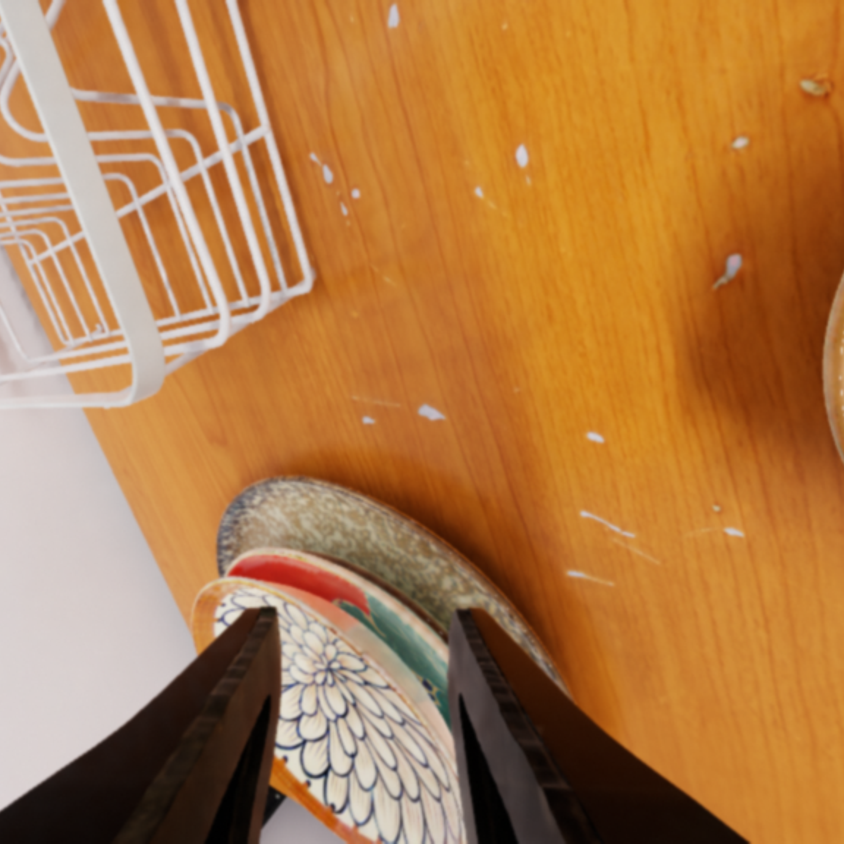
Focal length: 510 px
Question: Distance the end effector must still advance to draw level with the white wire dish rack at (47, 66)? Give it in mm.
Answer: Approximately 78mm.

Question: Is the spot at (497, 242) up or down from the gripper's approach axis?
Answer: Shift up.

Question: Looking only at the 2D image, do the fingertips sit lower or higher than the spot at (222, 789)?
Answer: In the 2D image, the fingertips appear higher than the spot at (222, 789).

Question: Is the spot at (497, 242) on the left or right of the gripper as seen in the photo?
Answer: From what I can see, right.

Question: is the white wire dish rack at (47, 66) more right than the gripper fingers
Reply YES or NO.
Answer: NO

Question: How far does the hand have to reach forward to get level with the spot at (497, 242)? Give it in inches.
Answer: About 5.1in, forward only.

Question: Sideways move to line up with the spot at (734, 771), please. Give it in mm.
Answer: My estimate is 156mm to the right.

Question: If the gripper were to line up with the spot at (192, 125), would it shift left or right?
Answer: Left, no doubt.

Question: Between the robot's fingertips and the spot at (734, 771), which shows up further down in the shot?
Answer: The spot at (734, 771) is further down in the shot.

